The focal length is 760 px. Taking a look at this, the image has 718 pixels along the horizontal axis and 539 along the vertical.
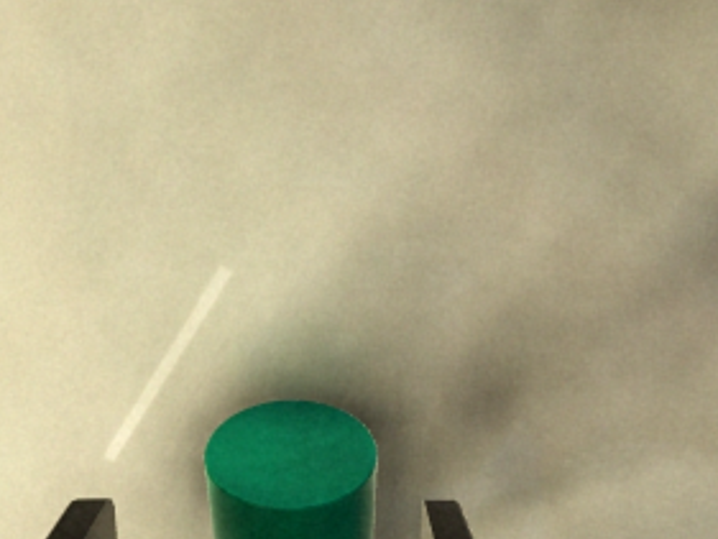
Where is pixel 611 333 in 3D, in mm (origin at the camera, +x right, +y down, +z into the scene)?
(46, 12, 140)

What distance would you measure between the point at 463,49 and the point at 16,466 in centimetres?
11.7

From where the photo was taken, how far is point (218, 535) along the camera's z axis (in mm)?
128

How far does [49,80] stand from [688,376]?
12.2cm

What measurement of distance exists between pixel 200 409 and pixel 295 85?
64 millimetres

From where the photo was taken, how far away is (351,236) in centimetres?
13.1

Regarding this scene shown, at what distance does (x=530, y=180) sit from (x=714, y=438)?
0.224 ft

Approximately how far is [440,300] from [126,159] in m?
0.06

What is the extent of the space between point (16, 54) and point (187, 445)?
77 millimetres

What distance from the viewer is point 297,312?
137 millimetres

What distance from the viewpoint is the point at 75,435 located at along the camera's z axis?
0.483 ft

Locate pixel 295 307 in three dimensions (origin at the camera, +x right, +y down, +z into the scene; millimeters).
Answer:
(-12, 7, 136)

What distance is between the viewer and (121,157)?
123 millimetres

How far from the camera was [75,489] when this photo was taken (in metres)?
0.15

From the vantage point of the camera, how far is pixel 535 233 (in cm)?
13.1

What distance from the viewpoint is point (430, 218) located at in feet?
0.42

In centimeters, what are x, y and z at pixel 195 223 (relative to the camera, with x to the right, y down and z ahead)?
(-2.8, -0.7, 12.9)

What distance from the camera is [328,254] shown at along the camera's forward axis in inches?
5.19
